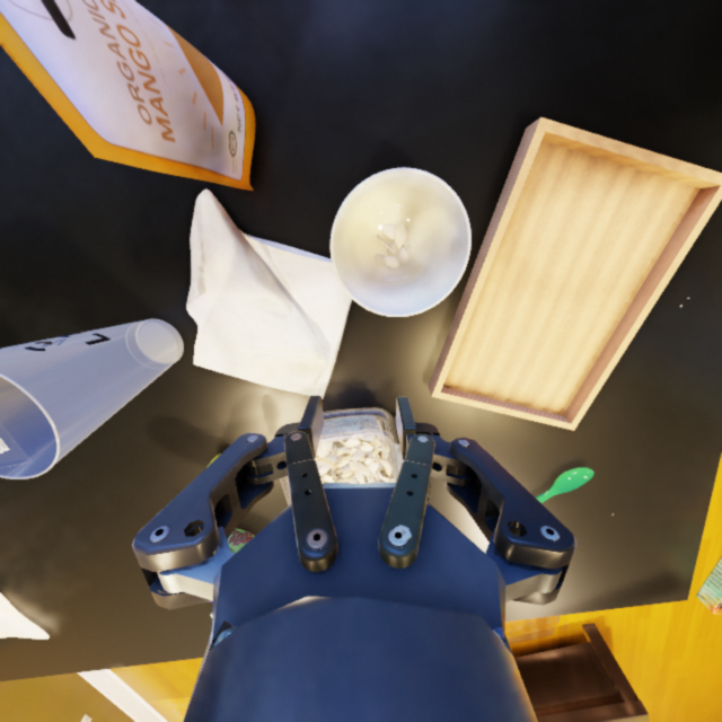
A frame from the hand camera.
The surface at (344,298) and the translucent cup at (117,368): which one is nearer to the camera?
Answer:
That's the translucent cup at (117,368).
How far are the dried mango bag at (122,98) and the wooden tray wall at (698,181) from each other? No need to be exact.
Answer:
The distance is about 0.43 metres.
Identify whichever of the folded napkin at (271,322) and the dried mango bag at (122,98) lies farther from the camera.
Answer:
The farther one is the folded napkin.
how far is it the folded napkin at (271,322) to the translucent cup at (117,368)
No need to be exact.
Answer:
About 0.14 metres apart.
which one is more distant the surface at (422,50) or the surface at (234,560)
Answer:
My answer is the surface at (422,50).
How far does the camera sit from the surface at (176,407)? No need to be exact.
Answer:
Maybe 0.39 metres.
